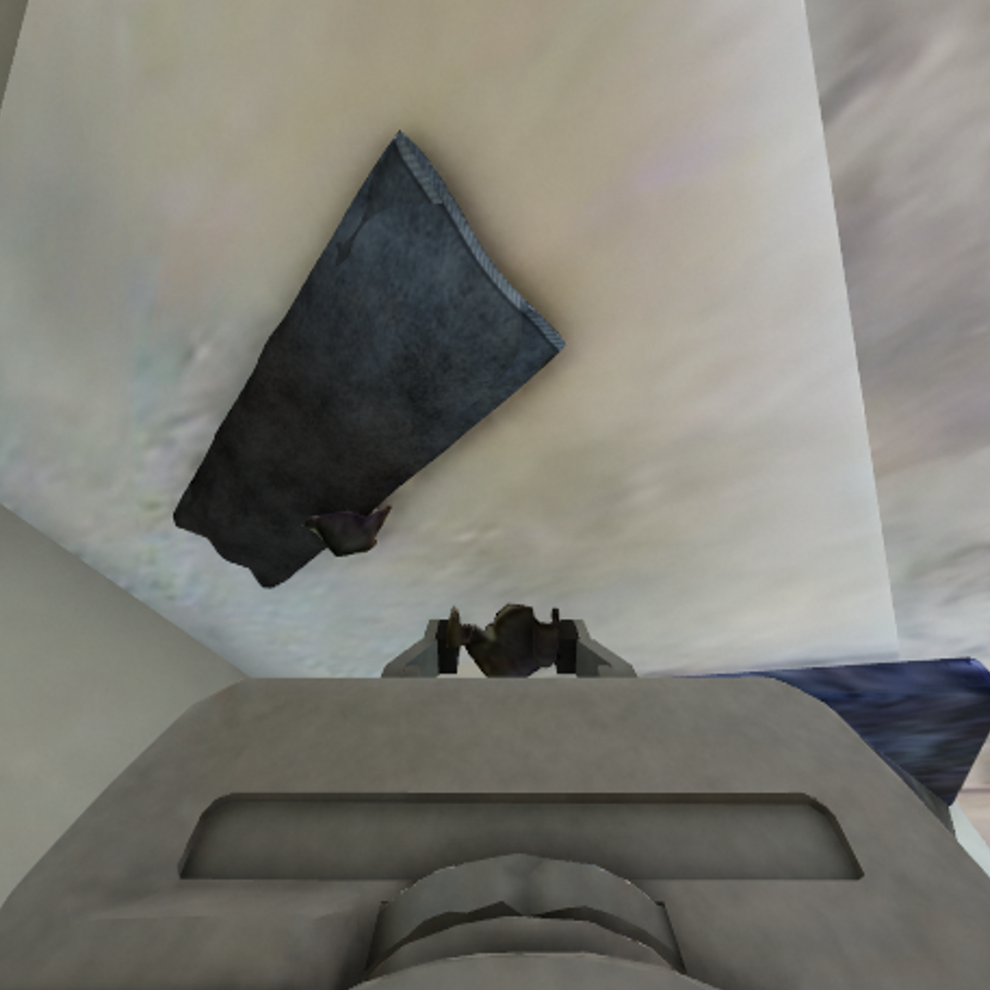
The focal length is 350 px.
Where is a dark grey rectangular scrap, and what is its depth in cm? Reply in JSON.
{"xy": [417, 315], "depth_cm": 11.9}
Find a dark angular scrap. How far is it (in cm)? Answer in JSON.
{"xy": [531, 648], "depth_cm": 16.7}
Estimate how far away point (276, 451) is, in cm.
16.5
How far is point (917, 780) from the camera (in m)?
0.208
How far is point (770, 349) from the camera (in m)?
0.120
